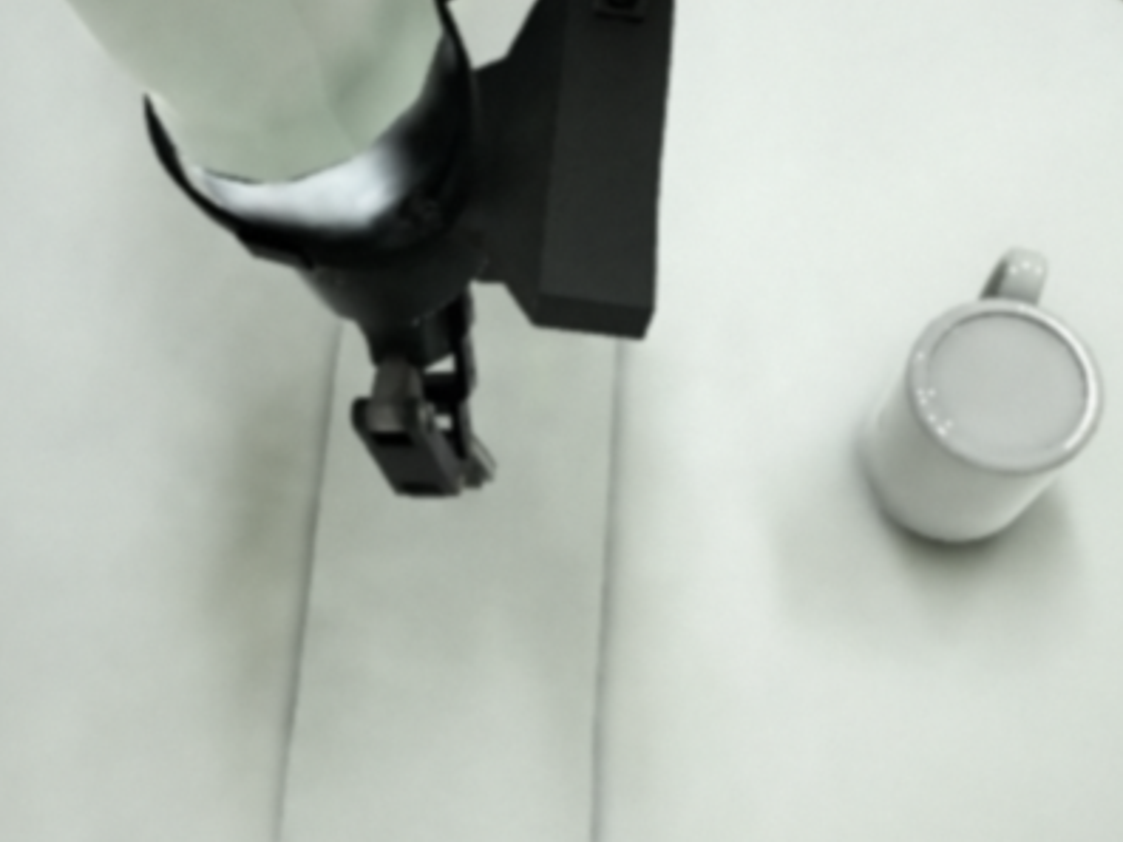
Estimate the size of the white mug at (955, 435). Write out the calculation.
Actual span ≈ 12.0 cm
Opposite edges: (884, 507), (1068, 323)
Apparent span = √((1068 − 884)² + (507 − 323)²) = 260 px
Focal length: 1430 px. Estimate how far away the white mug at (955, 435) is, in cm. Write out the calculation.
Distance = focal length × actual span / apparent span = 1430 × 12.0 / 260 = 66.0 cm
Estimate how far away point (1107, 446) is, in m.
0.695
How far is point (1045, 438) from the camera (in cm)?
60.0
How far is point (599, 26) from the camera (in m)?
0.442
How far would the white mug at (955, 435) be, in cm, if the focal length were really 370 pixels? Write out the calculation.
Distance = focal length × actual span / apparent span = 370 × 12.0 / 260 = 17.1 cm
